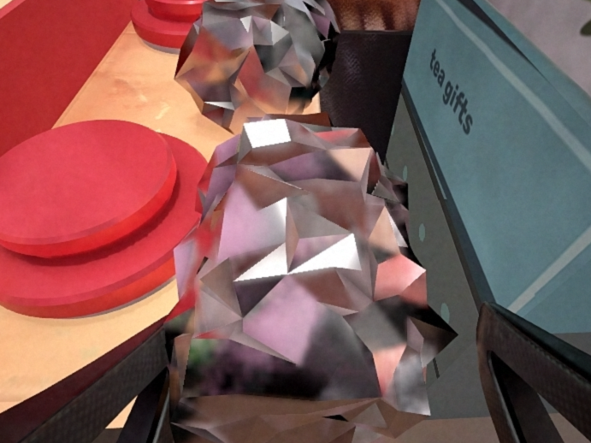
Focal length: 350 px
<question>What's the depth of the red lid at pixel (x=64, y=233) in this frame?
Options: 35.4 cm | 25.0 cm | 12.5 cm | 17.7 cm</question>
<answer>12.5 cm</answer>
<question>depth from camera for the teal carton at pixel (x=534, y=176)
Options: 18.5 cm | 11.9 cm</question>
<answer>18.5 cm</answer>
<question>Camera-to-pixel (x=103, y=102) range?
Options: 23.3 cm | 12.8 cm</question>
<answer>23.3 cm</answer>
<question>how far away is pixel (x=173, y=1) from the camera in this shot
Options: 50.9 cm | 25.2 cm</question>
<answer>25.2 cm</answer>
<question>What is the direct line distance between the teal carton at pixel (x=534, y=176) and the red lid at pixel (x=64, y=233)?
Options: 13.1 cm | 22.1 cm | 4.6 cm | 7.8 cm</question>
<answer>22.1 cm</answer>
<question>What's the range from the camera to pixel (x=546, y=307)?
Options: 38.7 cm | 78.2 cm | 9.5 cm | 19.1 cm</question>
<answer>19.1 cm</answer>
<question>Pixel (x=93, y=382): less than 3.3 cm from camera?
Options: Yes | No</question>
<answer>No</answer>
